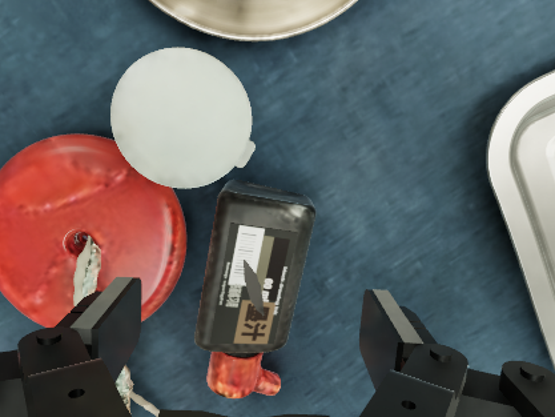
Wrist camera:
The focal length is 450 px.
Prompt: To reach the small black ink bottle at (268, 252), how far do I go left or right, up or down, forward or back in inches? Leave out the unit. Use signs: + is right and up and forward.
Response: (0.2, 0.1, 2.1)

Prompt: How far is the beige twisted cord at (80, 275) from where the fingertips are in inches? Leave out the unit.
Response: 3.8

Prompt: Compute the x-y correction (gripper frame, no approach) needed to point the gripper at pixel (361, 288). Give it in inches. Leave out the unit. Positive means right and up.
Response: (2.1, -1.1)

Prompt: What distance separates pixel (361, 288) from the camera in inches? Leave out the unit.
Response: 9.5

